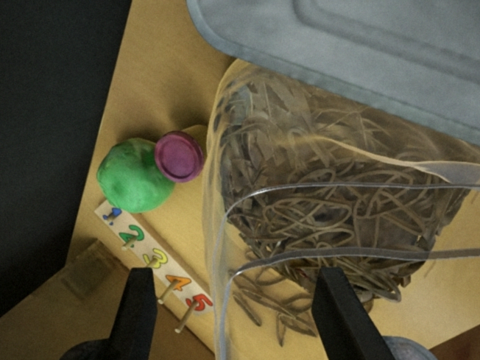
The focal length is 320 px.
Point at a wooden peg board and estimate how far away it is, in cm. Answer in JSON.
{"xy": [160, 260], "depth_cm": 43.4}
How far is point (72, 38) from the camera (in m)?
0.31
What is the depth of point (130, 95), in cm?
34.6
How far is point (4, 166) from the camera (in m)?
0.34
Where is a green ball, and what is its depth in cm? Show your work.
Location: (126, 168)
Endpoints: (116, 144), (152, 210)
Size in pixels = √((152 − 116)² + (210 − 144)²) = 75 px
Actual size ≈ 7.8 cm
Depth = focal length × actual size ÷ size in pixels = 320 × 7.8 ÷ 75 = 33.3 cm
